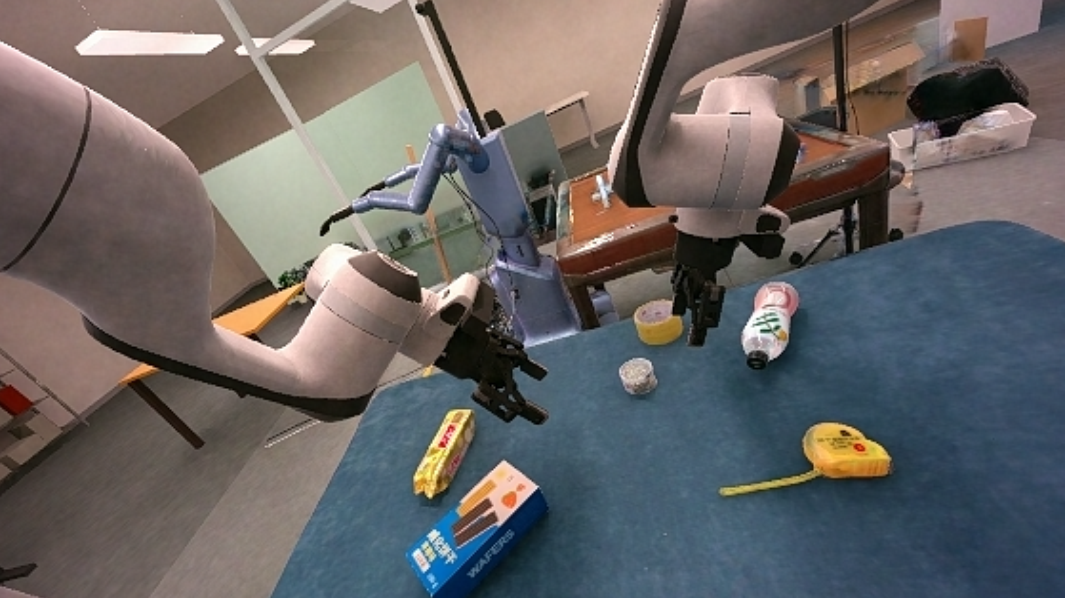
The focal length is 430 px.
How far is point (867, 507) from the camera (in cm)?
50.9
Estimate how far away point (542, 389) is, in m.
0.945
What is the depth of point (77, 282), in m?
0.232
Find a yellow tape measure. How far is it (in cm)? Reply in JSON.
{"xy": [848, 454], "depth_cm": 52.9}
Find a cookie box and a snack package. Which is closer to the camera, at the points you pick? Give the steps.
Cookie box: pixel (477, 517), depth ~ 66.6 cm
Snack package: pixel (446, 458), depth ~ 82.2 cm
Depths: 66.6 < 82.2
Closer to the camera: cookie box
